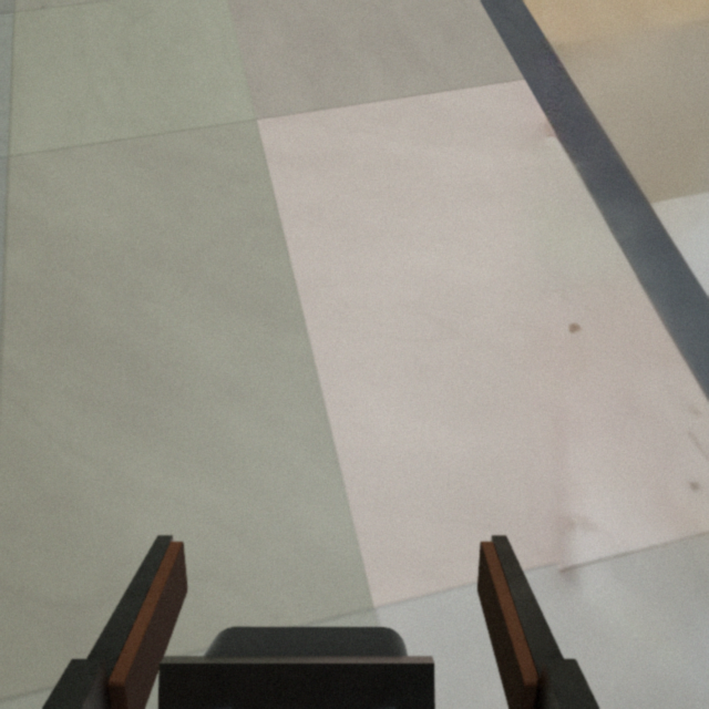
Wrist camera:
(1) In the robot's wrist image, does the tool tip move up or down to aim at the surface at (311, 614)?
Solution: down
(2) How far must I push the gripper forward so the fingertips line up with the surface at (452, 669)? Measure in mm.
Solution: 283
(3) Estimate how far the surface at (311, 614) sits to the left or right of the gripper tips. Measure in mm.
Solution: left by 29
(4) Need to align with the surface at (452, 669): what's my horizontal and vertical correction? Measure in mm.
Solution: right by 83 / down by 300
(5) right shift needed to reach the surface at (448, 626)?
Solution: Yes.
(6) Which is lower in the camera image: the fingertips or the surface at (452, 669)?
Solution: The surface at (452, 669).
